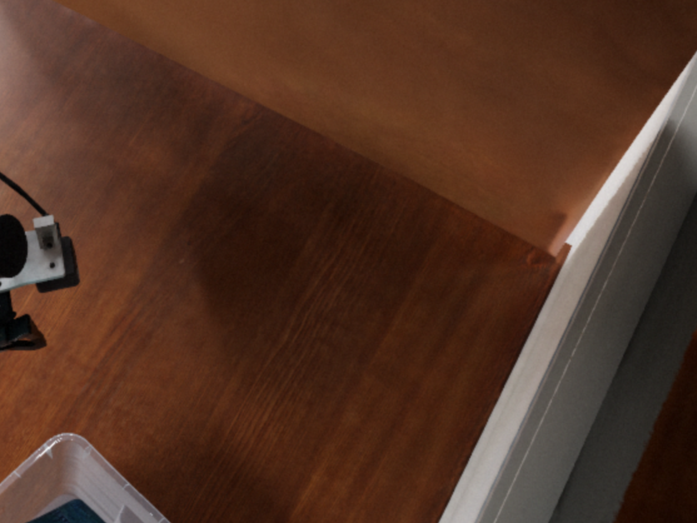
Distance of the surface at [172, 463] from the lens (metres)? Digits only. 1.8
Find the distance between the surface at [172, 463] and the surface at [145, 18]. Report lengths in metres. Digits only. 0.5
The surface at [145, 18] — depth (metres)? Digits only. 2.0
